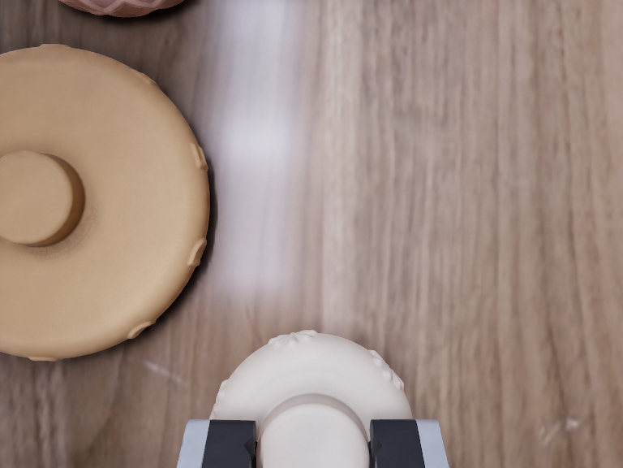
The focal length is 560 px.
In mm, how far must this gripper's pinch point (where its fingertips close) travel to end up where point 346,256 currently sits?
63

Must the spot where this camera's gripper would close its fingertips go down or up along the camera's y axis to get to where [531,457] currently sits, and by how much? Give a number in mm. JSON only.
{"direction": "down", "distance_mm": 25}

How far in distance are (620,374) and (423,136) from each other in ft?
0.319

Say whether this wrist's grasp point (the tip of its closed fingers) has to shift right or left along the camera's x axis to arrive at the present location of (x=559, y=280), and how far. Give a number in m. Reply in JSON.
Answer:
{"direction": "right", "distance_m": 0.078}

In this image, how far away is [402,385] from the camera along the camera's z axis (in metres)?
0.142

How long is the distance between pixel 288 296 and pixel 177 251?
0.126 ft

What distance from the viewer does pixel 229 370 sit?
177mm

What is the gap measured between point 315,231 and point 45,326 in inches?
3.30

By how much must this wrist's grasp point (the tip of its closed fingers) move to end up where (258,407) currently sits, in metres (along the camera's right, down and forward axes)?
(-0.013, -0.004, 0.005)

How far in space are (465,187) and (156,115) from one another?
0.318 ft

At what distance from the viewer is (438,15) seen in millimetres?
179

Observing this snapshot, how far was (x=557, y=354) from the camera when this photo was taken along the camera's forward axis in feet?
0.579

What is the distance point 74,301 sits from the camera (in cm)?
16.0

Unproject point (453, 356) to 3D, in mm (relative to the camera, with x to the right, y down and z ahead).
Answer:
(45, 39, 177)

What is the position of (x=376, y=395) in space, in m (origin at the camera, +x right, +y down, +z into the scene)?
(0.016, 0.039, 0.134)

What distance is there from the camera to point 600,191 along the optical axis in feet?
0.583

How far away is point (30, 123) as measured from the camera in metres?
0.161

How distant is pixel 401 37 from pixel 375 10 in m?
0.012

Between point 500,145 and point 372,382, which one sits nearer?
point 372,382

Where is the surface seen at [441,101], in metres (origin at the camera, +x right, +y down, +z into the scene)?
(0.042, -0.042, 0.179)

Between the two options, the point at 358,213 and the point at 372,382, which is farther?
the point at 358,213

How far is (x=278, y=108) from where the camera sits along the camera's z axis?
0.587 feet

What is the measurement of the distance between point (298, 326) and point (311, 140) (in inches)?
2.32

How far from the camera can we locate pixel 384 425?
120mm
